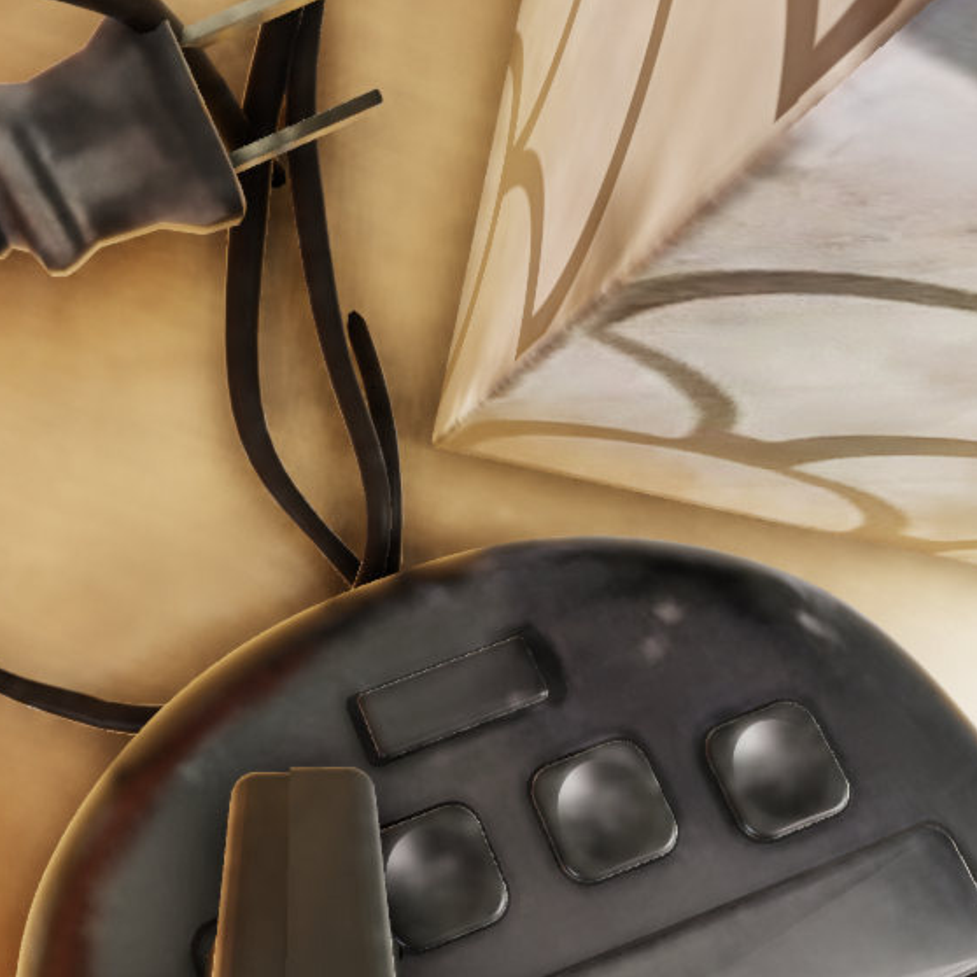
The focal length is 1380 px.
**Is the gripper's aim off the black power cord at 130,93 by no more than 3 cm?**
No

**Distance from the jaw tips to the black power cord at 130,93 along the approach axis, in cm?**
Close to 3.8 cm.

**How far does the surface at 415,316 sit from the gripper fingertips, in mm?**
About 74 mm from the surface at 415,316.

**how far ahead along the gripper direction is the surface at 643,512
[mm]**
About 57 mm, forward only.

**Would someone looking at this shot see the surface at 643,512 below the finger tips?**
No.

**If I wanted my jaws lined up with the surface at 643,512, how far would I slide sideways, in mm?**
40 mm to the right, more or less.

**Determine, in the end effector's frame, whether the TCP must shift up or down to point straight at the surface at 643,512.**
Move the gripper up.

